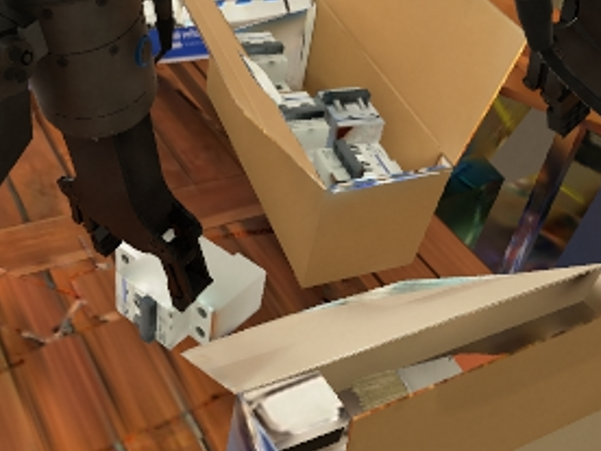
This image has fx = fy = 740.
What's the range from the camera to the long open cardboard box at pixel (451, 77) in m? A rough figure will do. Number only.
0.53

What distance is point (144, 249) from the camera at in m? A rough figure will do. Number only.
0.41

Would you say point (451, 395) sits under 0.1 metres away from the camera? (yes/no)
no

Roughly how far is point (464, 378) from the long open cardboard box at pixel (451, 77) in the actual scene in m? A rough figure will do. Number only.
0.28

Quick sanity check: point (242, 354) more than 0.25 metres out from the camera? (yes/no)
yes

